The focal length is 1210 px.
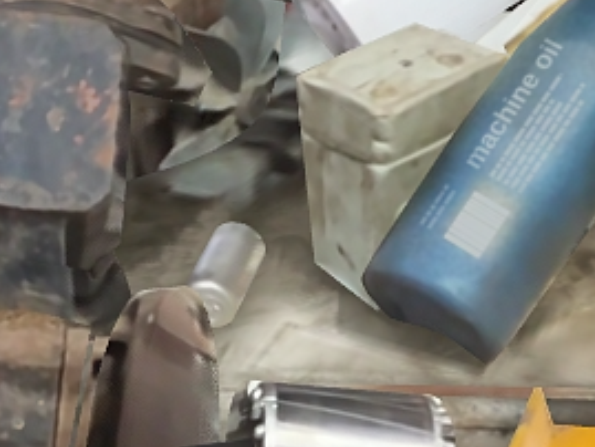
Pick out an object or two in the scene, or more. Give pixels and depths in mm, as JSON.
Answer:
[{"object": "small silver capacitor", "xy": [215, 273], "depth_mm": 615}]

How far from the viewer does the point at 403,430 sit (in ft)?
1.517

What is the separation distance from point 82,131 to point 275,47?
219 millimetres

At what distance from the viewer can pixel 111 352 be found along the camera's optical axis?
1.291 ft

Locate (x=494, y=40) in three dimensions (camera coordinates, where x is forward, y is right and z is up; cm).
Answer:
(70.5, 11.4, 10.5)

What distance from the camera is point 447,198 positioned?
0.571 metres

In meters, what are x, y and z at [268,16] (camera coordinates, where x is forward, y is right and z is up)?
(0.644, -0.015, 0.108)

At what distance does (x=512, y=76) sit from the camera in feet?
1.970

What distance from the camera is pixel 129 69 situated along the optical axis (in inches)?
18.35

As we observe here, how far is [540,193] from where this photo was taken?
56.6 centimetres

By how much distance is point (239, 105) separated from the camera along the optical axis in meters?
0.632

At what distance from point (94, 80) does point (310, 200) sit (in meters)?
0.210

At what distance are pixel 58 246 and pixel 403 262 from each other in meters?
0.181

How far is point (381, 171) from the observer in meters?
0.580
